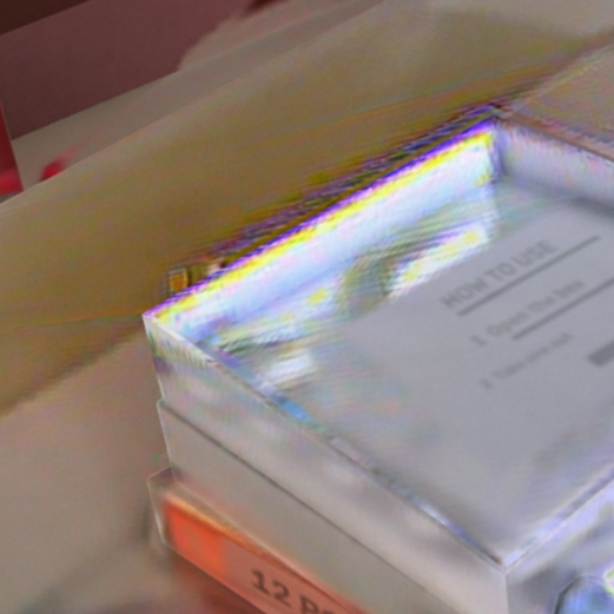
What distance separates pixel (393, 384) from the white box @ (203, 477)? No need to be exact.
Around 6 cm
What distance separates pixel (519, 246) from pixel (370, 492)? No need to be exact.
Around 11 cm
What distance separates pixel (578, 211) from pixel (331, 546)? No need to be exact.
Around 12 cm
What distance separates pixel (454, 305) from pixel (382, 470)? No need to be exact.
Around 7 cm
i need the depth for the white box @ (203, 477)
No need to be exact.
Around 40 cm
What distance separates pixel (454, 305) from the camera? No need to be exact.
Around 39 cm
